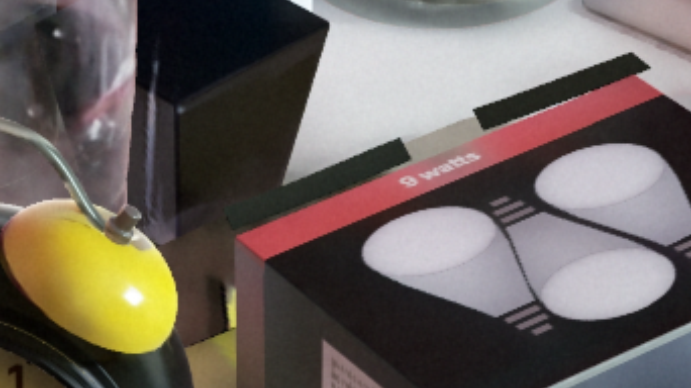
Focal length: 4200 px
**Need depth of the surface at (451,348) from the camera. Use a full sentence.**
The surface at (451,348) has a depth from the camera of 116.7 cm.

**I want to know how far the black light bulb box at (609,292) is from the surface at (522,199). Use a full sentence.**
Measured point to point, the black light bulb box at (609,292) and the surface at (522,199) are 5.1 cm apart.

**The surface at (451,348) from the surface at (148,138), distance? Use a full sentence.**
The vector from the surface at (451,348) to the surface at (148,138) has a length of 15.9 cm.

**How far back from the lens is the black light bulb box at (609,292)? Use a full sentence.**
The camera is separated from the black light bulb box at (609,292) by 118.9 cm.

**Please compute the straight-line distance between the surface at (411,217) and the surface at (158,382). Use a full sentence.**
The 3D distance between the surface at (411,217) and the surface at (158,382) comes to 13.4 cm.

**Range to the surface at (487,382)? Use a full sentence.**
The surface at (487,382) appears at a camera distance of 115.4 cm.

